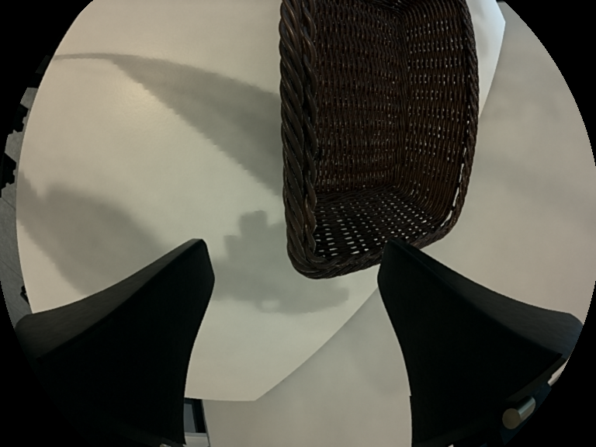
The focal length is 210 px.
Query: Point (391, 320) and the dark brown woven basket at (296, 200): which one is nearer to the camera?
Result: Point (391, 320) is in front.
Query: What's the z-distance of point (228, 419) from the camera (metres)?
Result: Depth: 0.497 m.
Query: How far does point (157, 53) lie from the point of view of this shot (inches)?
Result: Estimated at 4.1 in.
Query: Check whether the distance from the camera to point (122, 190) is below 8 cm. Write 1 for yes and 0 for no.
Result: 0
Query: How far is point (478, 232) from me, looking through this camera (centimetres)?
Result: Depth: 25.3 cm.
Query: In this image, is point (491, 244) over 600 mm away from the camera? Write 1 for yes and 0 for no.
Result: 0
